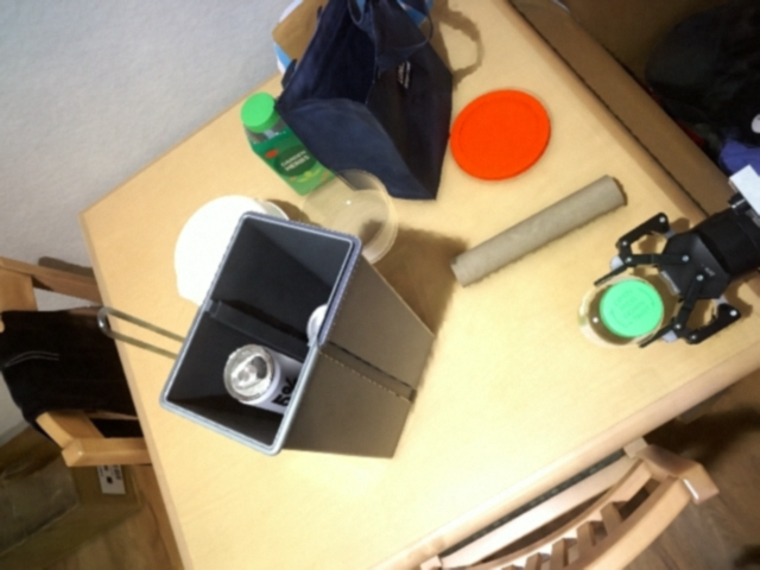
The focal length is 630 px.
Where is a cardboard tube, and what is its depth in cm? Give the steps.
Position in the image: (515, 248)
Opposite edges: (454, 273), (618, 188)
Size in the image = √((618 − 454)² + (273 − 188)²) = 185 px
True size ≈ 25.1 cm
Distance from the camera = focal length × true size / size in the image = 630 × 25.1 / 185 = 85.5 cm
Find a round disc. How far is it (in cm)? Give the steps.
Position in the image: (500, 121)
Opposite edges: (453, 158), (546, 112)
Size in the image = √((546 − 453)² + (158 − 112)²) = 104 px
True size ≈ 15.6 cm
Distance from the camera = focal length × true size / size in the image = 630 × 15.6 / 104 = 94.5 cm
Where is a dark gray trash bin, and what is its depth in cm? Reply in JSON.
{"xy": [382, 331], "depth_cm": 73.4}
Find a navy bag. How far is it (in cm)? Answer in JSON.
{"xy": [359, 76], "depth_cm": 100.7}
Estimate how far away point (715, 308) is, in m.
0.688
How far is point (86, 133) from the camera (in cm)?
115.8
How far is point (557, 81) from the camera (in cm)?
98.8
